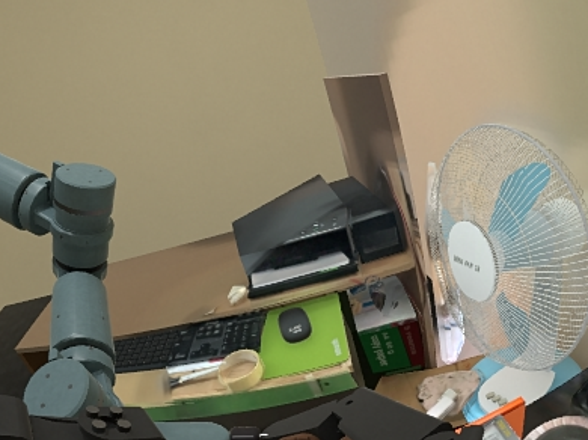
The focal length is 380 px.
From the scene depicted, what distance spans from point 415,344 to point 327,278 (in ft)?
1.058

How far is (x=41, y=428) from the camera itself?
7.6 cm

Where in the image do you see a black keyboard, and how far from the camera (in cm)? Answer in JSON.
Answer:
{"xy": [172, 347], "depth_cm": 75.8}

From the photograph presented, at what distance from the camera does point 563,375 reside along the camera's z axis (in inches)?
24.24

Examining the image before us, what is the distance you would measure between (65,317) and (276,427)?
29.5cm

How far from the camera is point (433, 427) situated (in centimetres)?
7.0

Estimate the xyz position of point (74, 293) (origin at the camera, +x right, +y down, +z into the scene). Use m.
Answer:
(-0.224, 0.080, 0.346)

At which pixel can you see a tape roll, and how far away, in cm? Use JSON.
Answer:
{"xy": [232, 359], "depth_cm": 66.7}

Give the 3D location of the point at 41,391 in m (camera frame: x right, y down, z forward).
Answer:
(-0.186, 0.133, 0.225)

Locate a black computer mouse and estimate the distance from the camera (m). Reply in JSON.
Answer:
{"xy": [297, 329], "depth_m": 0.691}

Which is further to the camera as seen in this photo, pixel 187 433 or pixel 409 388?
pixel 409 388

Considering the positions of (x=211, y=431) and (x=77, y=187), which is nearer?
(x=211, y=431)

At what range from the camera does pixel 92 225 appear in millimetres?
392

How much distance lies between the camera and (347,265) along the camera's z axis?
78.5 cm

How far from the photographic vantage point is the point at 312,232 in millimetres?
797

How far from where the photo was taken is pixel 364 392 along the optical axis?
10.8cm

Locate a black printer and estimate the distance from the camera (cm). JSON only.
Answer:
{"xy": [270, 240], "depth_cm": 82.2}

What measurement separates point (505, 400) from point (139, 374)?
72.8 centimetres

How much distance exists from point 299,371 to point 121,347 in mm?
431

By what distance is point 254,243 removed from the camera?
831 mm

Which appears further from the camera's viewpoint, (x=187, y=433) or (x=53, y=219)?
(x=53, y=219)
